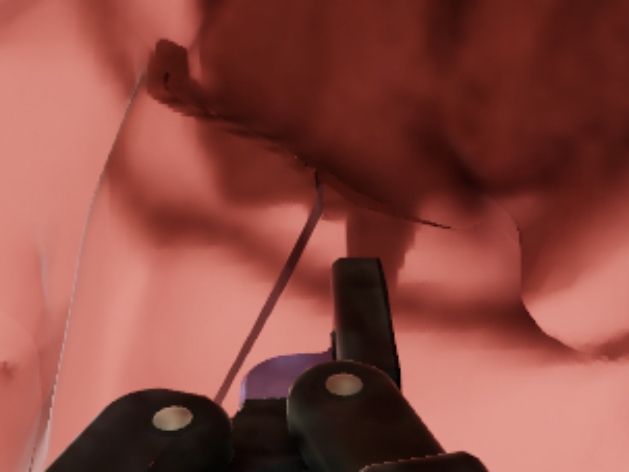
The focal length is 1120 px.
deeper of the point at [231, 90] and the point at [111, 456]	point at [231, 90]
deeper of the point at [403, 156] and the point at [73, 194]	point at [73, 194]
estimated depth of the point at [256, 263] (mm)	184
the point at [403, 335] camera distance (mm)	191
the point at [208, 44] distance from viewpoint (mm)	184
